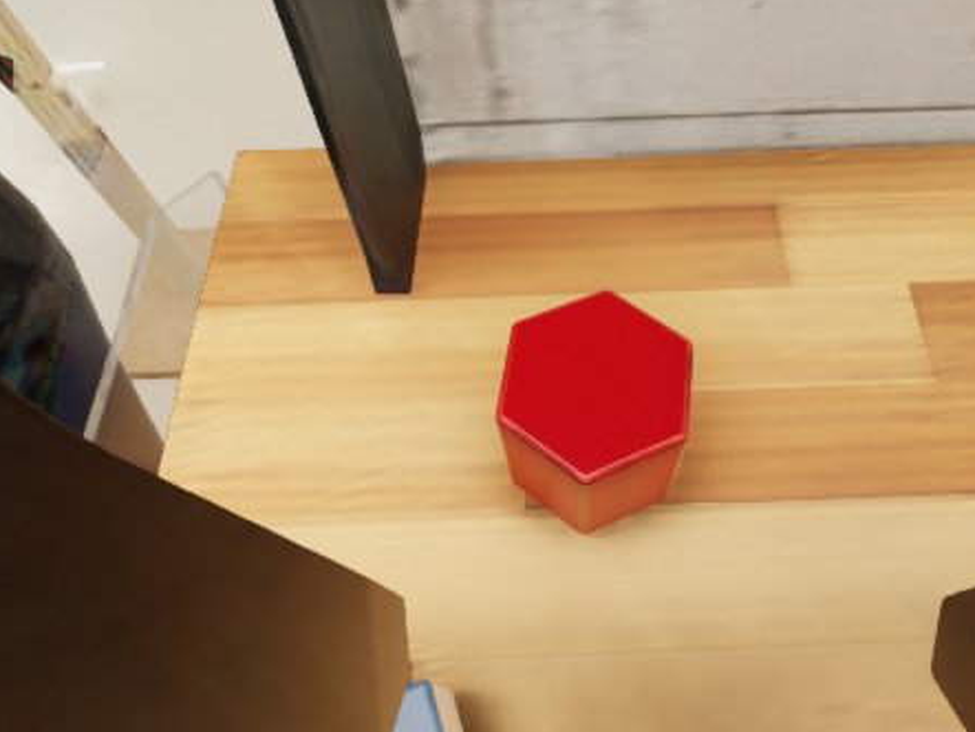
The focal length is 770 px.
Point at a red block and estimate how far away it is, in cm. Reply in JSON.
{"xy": [563, 422], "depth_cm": 14.6}
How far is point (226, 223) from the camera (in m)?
0.218
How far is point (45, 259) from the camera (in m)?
0.399
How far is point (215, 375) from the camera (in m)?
0.196
